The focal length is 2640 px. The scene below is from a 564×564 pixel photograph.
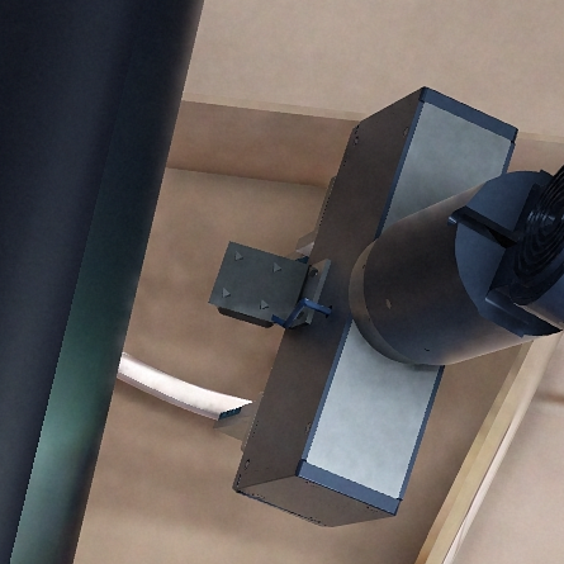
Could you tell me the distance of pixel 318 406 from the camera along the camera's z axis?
974 mm

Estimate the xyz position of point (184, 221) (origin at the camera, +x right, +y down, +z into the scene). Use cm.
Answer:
(-4.5, -2.8, 121.3)

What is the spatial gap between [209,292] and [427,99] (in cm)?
22.6

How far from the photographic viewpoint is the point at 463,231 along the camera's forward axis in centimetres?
88.9

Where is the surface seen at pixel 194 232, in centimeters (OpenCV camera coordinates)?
(-4.0, -2.3, 121.1)

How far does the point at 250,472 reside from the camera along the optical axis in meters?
1.020

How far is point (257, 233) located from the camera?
1209 mm

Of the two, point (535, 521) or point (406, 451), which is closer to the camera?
point (406, 451)

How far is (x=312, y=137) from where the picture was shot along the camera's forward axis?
1153 millimetres

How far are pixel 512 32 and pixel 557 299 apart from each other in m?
0.414

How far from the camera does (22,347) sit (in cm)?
90.1

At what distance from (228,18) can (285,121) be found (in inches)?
4.92

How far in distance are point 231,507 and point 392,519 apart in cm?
7.2

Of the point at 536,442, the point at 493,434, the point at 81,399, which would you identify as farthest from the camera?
the point at 536,442

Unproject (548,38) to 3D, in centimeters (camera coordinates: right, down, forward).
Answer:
(12.5, -11.4, 123.2)

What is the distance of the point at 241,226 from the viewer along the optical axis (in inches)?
47.65

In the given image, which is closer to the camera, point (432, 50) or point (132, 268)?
point (132, 268)

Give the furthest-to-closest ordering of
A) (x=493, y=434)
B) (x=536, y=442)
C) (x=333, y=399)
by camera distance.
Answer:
(x=536, y=442), (x=493, y=434), (x=333, y=399)

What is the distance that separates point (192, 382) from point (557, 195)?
0.359 metres

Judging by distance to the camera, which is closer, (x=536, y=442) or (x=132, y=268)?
(x=132, y=268)

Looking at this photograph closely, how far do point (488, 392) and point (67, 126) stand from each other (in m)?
0.324

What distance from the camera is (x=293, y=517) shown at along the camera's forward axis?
1.169 metres

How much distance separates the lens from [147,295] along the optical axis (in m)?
1.204
